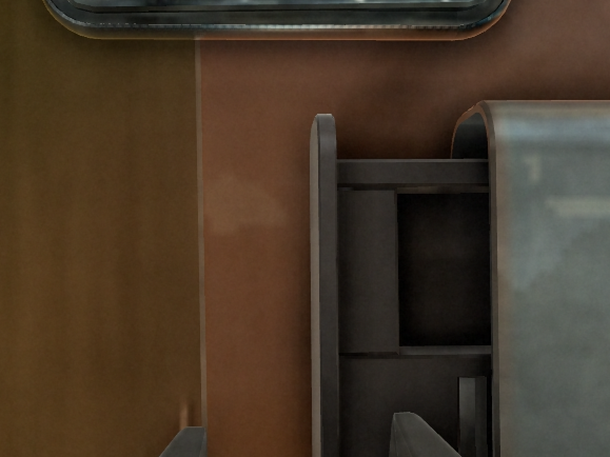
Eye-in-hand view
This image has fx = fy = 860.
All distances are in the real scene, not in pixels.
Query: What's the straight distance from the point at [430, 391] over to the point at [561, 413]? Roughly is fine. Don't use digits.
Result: Two centimetres
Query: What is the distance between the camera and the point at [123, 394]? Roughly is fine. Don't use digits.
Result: Fourteen centimetres
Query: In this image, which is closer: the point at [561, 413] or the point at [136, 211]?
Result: The point at [561, 413]
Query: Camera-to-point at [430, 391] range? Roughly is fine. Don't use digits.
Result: Twelve centimetres
